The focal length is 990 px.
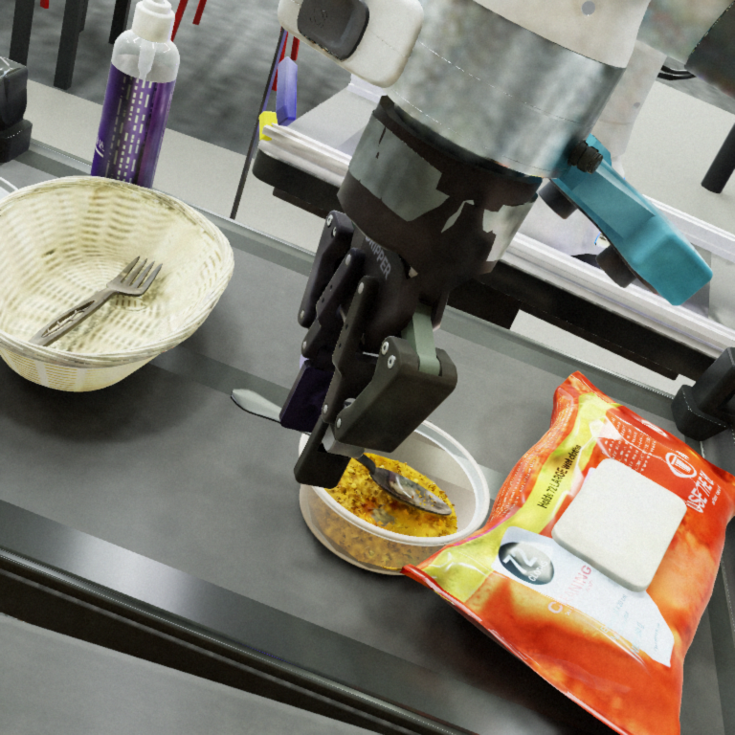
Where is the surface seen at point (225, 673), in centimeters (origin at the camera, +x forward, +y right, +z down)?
(48.7, -7.0, 15.1)

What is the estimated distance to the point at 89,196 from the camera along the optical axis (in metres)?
0.719

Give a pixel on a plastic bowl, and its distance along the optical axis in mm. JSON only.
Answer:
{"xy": [358, 541], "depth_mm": 549}

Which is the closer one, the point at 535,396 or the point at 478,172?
the point at 478,172

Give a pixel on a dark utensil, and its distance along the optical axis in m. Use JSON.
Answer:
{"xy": [404, 485], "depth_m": 0.613}

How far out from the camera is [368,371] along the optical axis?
43.1 cm

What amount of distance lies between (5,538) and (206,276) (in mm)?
258

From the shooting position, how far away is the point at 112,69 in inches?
27.49

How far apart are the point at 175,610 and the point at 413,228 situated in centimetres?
23.8

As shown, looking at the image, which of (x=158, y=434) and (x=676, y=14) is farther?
(x=158, y=434)

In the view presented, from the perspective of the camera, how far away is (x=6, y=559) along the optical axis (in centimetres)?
48.2

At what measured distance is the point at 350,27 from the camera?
380mm

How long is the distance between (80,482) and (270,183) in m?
0.546

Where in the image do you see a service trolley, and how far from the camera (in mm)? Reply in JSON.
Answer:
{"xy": [254, 634], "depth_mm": 502}

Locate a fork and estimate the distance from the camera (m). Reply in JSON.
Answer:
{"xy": [134, 289], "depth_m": 0.700}

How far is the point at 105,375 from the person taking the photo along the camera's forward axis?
578 mm

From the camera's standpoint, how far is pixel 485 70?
35.0 centimetres

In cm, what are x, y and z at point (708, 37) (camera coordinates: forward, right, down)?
(41.2, 14.2, -13.8)

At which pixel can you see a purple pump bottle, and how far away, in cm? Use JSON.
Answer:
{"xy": [151, 93], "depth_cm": 69.9}

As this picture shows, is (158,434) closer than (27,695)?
No

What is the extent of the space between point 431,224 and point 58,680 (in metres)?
0.239

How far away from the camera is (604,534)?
0.580 meters

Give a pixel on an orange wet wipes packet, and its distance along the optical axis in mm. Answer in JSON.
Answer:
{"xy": [622, 532], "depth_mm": 588}
